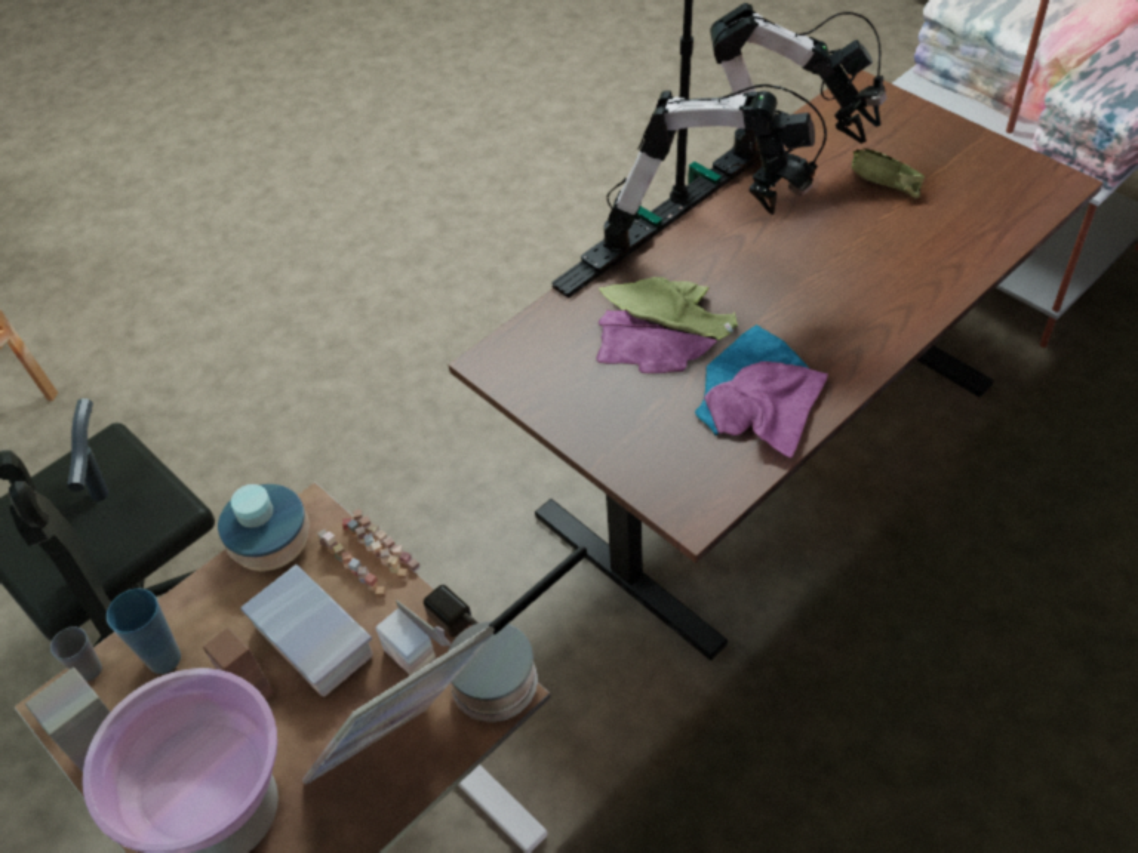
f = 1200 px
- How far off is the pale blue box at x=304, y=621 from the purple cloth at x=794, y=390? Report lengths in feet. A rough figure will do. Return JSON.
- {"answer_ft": 4}
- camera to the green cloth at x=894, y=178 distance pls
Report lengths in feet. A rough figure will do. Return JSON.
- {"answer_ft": 10}
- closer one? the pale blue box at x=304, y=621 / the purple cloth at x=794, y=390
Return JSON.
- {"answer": "pale blue box"}
